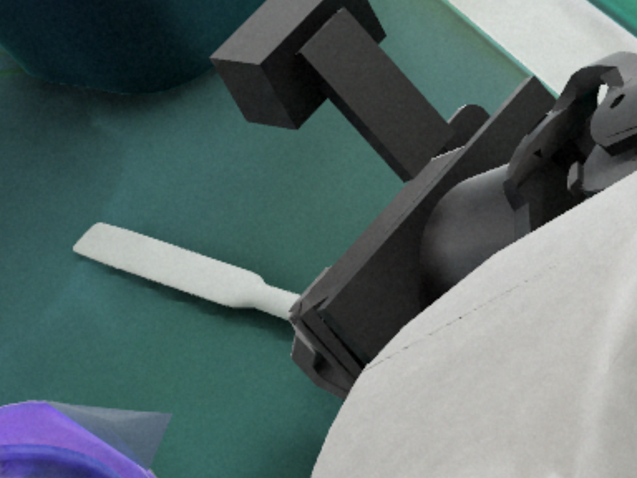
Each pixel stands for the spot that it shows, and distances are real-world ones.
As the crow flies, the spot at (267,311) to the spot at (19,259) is 0.134 meters.
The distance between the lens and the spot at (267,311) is 0.740 meters.
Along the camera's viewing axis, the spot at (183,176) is 0.826 meters out.
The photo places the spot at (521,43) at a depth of 0.810 meters.
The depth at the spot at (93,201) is 0.836 meters.
